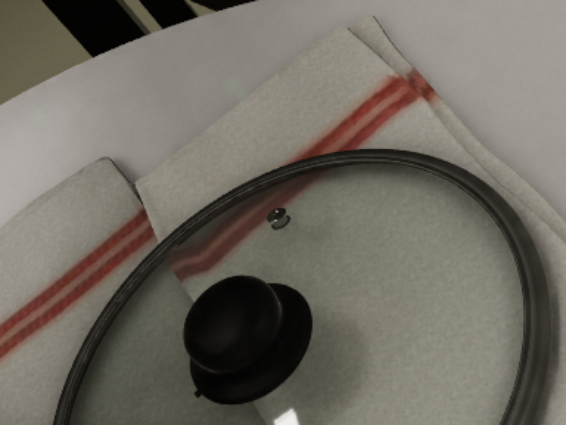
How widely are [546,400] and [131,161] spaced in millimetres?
325

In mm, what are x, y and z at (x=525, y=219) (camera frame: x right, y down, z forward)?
(105, 3, 597)

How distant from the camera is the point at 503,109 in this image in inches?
25.75

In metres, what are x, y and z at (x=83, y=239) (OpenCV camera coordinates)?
(-0.107, 0.015, 0.744)

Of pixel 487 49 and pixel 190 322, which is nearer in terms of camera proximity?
pixel 190 322

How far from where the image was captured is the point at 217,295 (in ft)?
1.898

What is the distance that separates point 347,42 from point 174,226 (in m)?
0.134

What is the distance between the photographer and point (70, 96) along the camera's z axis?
85.4 cm

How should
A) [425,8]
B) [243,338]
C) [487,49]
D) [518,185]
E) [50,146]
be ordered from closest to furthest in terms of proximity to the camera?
[243,338] < [518,185] < [487,49] < [425,8] < [50,146]

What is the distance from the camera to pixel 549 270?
573 millimetres

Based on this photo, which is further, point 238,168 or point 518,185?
point 238,168

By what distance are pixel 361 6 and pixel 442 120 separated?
120 millimetres

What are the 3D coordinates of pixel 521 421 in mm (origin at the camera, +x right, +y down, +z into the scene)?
(91, 79, 526)

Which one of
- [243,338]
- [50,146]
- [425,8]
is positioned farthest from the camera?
[50,146]

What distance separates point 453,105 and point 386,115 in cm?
3.3

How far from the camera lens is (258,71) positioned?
0.771 meters

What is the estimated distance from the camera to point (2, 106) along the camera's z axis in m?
0.888

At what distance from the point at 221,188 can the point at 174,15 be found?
35.38 inches

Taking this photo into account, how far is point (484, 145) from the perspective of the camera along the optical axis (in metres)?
0.647

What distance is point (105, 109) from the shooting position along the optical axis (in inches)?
32.50

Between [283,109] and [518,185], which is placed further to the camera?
[283,109]

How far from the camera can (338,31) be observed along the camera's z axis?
74.3cm

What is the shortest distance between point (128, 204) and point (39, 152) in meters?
0.117
